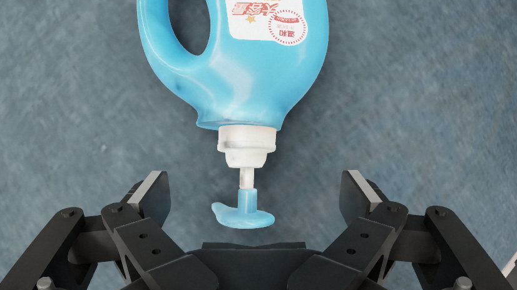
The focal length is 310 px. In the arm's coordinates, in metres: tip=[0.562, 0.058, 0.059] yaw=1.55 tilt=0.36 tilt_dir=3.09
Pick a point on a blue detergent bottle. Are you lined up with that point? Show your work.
Blue detergent bottle: at (275, 67)
Spot straight below the gripper: (253, 176)
Error right in the picture ≈ 0.013 m
Error up in the picture ≈ 0.064 m
Picture right, in the arm's axes = (cos(yaw), sin(yaw)) = (cos(1.55), sin(1.55)) = (0.021, 1.000)
Picture up, in the arm's axes = (-sin(yaw), cos(yaw)) = (-1.000, 0.021)
Move = error right × picture right + error up × picture up = 0.013 × (0.021, 1.000) + 0.064 × (-1.000, 0.021) = (-0.064, 0.014) m
New position = tip + move = (0.562, 0.058) + (-0.064, 0.014) = (0.498, 0.072) m
Length of the move = √((-0.064)² + 0.014²) = 0.066 m
Lined up (within 0.02 m)? 0.066 ≥ 0.02, so no
